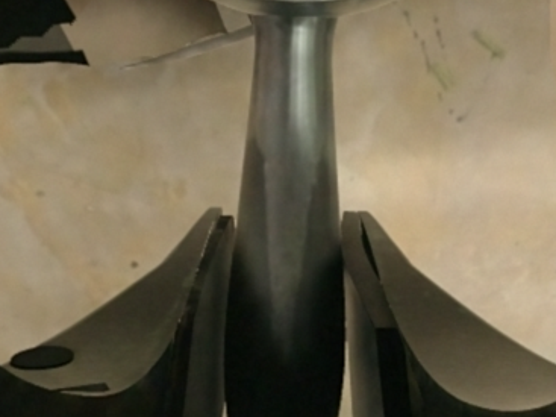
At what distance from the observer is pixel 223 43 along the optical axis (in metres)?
0.157

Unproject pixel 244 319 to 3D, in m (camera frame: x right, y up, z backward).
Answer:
(-0.005, -0.018, -0.118)

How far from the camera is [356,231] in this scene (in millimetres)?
132

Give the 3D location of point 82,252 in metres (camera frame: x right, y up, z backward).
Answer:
(-0.066, -0.014, -0.240)

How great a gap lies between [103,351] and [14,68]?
0.506 ft

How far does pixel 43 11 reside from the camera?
0.433 ft

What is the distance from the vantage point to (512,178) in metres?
0.233

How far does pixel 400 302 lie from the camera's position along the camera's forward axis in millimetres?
97

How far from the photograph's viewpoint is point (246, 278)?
0.119m

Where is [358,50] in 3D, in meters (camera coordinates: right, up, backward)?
(0.024, 0.048, -0.212)

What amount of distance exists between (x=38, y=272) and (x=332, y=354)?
15.4cm

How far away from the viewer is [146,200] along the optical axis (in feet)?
0.763

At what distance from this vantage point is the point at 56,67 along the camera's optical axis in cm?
21.2

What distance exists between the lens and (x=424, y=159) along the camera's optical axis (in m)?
0.229
